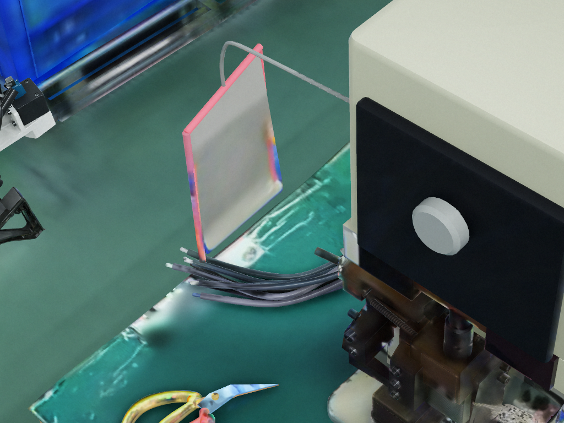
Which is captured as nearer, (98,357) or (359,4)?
(98,357)

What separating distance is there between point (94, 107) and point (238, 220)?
5.217 ft

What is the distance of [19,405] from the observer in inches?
93.60

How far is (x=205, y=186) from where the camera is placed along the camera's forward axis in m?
1.290

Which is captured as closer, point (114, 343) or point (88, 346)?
point (114, 343)

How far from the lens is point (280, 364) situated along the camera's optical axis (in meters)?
1.442

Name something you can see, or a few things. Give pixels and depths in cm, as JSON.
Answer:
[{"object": "dark grey cable", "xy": [244, 286], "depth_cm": 148.7}, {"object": "grey board", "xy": [243, 145], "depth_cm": 132.9}]

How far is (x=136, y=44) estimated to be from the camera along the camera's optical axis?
114.27 inches

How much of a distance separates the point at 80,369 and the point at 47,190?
1339mm

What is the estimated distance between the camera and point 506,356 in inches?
43.54

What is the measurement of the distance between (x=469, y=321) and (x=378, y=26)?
27.6cm

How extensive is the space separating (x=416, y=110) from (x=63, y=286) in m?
1.664

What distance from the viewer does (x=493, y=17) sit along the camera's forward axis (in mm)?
1019

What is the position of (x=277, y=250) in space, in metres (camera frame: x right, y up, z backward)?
(-0.005, -0.047, -1.554)

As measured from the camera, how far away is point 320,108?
2.872 metres

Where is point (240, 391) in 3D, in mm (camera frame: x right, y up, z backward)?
(-44, -194, -1403)

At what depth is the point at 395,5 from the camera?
1035mm

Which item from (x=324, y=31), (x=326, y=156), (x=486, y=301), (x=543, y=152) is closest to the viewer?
(x=543, y=152)
